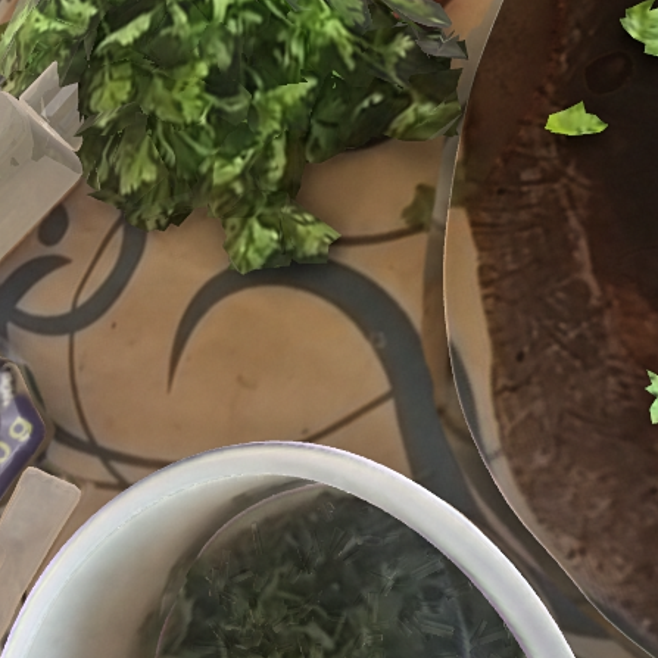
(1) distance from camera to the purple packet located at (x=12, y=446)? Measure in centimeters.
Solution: The purple packet located at (x=12, y=446) sits about 25.2 centimetres away.
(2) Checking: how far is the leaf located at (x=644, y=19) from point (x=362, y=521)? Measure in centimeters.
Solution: It comes to 19.3 centimetres.
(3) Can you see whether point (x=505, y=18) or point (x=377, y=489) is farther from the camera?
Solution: I'd go with point (x=505, y=18).
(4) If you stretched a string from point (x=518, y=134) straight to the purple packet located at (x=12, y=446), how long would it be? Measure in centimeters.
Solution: approx 22.4 centimetres
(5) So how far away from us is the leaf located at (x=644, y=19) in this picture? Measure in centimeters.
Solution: I'd estimate 21.0 centimetres.
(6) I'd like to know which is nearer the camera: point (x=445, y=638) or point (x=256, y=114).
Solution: Pretty sure it's point (x=445, y=638).
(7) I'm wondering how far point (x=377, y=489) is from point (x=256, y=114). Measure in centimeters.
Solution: That's roughly 16.2 centimetres.
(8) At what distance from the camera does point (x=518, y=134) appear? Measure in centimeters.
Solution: Depth: 21.8 centimetres.
